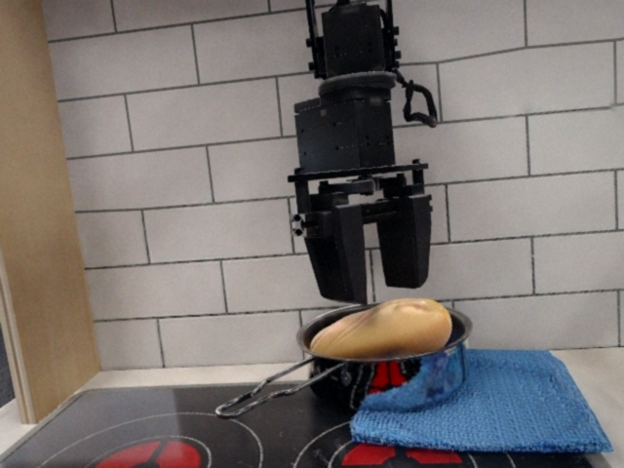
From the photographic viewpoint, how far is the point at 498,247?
0.329 metres

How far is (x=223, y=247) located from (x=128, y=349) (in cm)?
10.2

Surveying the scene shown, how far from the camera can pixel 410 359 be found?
25.0 cm

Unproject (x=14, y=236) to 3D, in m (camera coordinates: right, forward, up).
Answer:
(-0.166, 0.296, -0.001)

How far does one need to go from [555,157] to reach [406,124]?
3.57 inches

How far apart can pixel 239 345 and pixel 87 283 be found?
11.3 cm

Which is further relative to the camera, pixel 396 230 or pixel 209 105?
pixel 209 105

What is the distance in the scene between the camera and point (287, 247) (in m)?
0.344

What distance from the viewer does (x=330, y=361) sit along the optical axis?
263 mm

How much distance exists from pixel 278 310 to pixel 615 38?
259 millimetres

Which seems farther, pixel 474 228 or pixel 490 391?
pixel 474 228

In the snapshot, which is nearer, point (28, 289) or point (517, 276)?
point (28, 289)

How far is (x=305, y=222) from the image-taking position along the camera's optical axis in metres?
0.242

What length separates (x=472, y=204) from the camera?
0.327 m

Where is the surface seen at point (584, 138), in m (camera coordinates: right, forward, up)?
(0.161, 0.314, 0.056)

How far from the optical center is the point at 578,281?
1.073 feet

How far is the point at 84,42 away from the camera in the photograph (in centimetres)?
33.8
